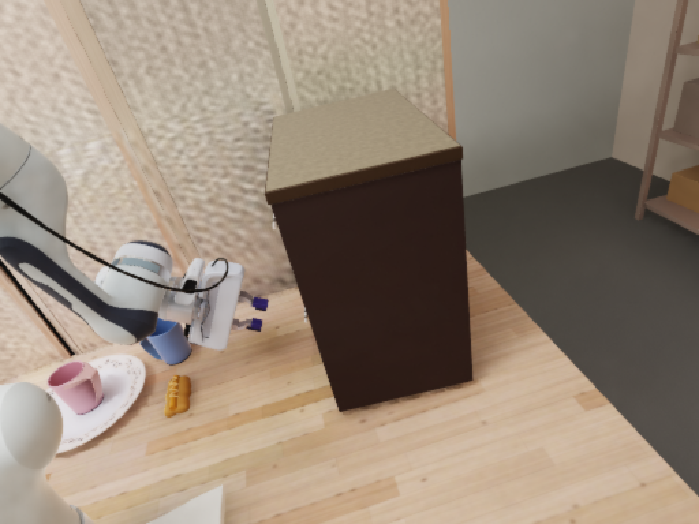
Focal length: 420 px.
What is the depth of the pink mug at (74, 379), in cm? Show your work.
Real size ≈ 12.1 cm
Endpoints: (60, 365), (99, 404)
Size in pixels = sqrt((99 - 60)^2 + (404 - 365)^2) = 55 px
Depth = focal length * real size / size in pixels = 420 * 12.1 / 55 = 92.4 cm
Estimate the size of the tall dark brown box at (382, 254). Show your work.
Real size ≈ 58.3 cm
Endpoints: (346, 99), (416, 394)
Size in pixels = sqrt((416 - 346)^2 + (394 - 99)^2) = 303 px
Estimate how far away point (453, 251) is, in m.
0.640
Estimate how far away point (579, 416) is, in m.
0.717
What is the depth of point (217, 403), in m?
0.900
